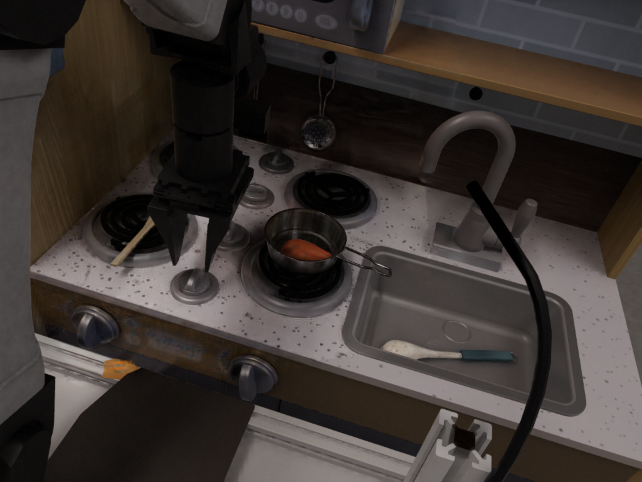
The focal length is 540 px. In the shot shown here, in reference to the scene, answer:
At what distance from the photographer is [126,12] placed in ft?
2.10

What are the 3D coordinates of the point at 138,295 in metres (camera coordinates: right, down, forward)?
(-0.201, 0.060, 0.590)

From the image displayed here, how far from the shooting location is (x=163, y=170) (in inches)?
21.21

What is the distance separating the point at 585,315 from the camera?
0.67m

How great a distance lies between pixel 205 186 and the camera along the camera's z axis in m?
0.53

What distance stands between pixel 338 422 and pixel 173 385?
8.86 inches

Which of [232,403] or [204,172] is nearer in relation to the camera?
[232,403]

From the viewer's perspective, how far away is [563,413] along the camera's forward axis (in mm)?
550

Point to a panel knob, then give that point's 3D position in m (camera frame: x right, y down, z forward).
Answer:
(91, 321), at (-0.256, 0.090, 0.599)

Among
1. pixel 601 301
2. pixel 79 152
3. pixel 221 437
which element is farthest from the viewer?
pixel 601 301

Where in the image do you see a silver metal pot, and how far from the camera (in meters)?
(331, 231), 0.669 meters

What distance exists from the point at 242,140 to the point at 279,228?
25.9cm

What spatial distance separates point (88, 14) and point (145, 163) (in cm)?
24.3

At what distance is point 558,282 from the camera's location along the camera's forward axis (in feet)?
2.33

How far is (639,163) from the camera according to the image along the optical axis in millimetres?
732

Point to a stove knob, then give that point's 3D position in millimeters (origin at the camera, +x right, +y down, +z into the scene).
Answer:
[195,278], at (-138, 42, 593)

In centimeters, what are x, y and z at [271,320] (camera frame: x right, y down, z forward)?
(-5.4, 8.7, 59.1)

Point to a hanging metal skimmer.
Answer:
(331,136)

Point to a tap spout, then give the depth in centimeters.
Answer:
(498, 167), 63.6 centimeters

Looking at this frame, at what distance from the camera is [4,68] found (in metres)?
0.22

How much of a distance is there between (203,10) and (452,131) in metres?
0.31

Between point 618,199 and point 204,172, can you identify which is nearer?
point 204,172
